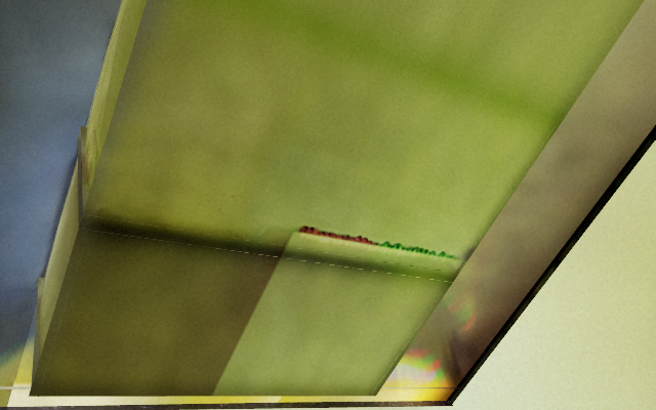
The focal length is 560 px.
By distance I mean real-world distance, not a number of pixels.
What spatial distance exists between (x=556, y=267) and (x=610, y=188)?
37.5 cm

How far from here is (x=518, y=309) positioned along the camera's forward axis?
2353 millimetres

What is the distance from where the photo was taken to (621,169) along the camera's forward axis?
2061mm

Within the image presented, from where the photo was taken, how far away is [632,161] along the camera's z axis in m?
2.055

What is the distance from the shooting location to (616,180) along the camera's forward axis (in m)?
2.088

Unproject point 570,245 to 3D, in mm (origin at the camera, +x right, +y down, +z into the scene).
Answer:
(960, 160, 2211)

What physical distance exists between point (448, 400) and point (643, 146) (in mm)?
1382

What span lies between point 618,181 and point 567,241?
0.961ft

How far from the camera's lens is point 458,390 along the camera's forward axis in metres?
2.564

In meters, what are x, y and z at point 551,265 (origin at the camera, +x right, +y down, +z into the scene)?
(0.906, 0.247, 2.259)

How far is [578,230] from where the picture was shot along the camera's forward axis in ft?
7.159

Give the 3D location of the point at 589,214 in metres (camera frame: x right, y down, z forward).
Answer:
(1.009, 0.038, 2.150)

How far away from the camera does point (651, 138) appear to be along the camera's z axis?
2012mm

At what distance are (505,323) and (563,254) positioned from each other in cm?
38.7

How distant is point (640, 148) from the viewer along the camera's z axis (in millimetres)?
2026

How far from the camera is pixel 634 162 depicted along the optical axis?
2.048 metres
